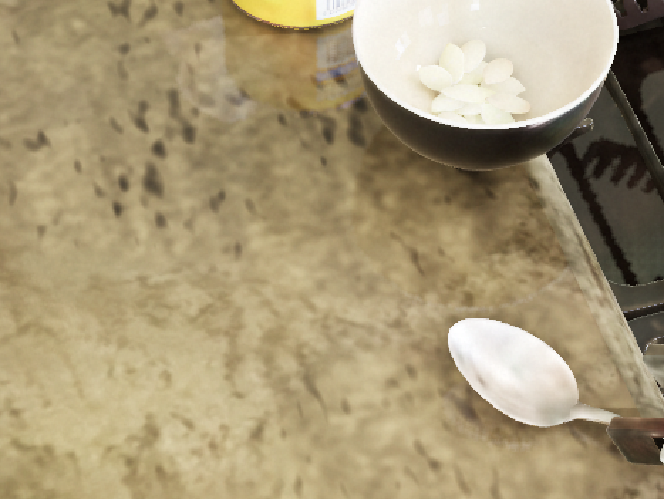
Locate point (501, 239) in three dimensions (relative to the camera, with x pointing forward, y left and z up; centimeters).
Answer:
(80.1, -7.3, 0.4)

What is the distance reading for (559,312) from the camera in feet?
2.553

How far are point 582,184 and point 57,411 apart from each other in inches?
15.53

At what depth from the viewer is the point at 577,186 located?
1.033 m

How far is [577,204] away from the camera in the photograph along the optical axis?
3.364 feet

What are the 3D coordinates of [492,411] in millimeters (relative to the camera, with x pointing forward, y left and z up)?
(749, -65, -66)

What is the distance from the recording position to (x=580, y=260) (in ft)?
2.609

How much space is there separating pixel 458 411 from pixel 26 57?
10.99 inches

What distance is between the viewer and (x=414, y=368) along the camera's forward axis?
0.762 m

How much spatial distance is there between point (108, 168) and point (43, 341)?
0.097 meters

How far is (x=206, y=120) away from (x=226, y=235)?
0.068 metres

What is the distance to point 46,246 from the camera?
0.800 meters

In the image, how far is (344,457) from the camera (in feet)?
2.417

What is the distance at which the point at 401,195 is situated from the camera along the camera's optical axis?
81.6 cm

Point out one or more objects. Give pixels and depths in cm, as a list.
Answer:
- metal spoon [485, 357]: 74.9 cm
- black bowl [432, 6]: 84.0 cm
